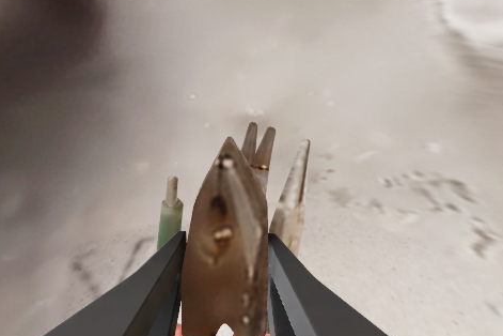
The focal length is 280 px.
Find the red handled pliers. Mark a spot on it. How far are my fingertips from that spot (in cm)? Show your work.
Where the fingertips would meet: pixel (226, 245), depth: about 10.9 cm
Red handled pliers: pixel (237, 299), depth: about 9.9 cm
Forward = object depth - fingertip depth = 9.9 - 10.9 = -1.0 cm
Right of the fingertips: about 0.4 cm
Down from the fingertips: about 1.5 cm
Total distance = sqrt(forward^2 + right^2 + down^2) = sqrt((-1.0)^2 + 0.4^2 + 1.5^2) = 1.8 cm
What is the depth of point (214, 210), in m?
0.09
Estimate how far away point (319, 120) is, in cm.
11.8
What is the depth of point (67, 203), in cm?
11.7
